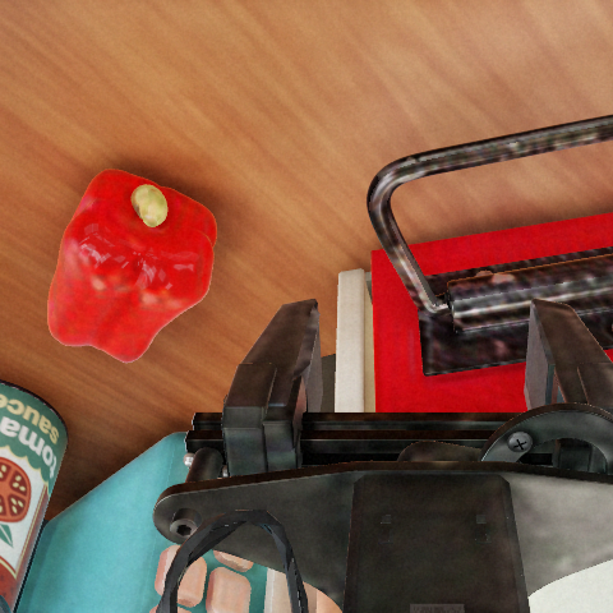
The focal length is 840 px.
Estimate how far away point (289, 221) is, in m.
0.29
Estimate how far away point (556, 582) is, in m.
0.26
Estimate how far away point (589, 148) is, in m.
0.28
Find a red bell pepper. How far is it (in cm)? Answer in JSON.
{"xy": [146, 244], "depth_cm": 25.3}
